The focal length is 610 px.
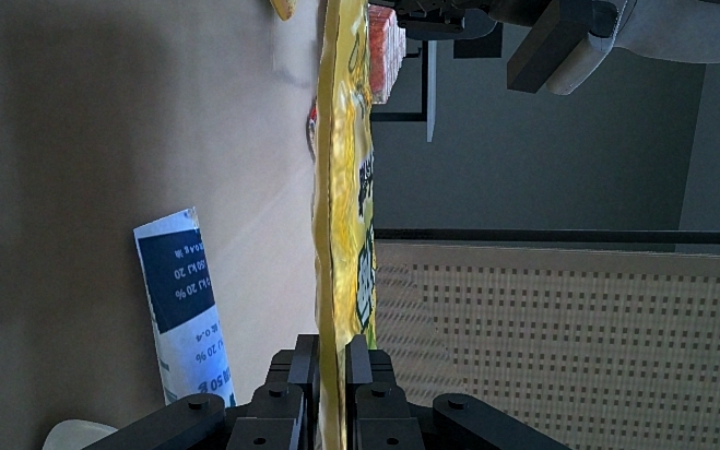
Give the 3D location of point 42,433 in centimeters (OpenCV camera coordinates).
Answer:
(-12.2, 8.0, 22.9)

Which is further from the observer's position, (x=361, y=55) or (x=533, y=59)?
(x=533, y=59)

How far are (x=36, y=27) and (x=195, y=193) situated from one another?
153mm

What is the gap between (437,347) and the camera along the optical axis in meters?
1.134

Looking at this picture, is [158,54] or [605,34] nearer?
[158,54]

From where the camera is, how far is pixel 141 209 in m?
0.298

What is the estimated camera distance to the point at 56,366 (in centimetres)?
23.6

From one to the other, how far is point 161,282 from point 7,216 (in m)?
0.099

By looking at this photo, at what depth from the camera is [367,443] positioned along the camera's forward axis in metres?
0.117

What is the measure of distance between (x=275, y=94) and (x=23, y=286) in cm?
33.3

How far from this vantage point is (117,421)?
282mm

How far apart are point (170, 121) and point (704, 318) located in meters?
1.011

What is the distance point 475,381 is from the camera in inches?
44.99

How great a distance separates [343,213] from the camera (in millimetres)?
177

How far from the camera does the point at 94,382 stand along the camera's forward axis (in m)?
0.263

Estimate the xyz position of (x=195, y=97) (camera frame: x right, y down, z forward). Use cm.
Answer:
(-9.8, -7.5, 35.5)

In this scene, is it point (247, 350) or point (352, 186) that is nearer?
point (352, 186)
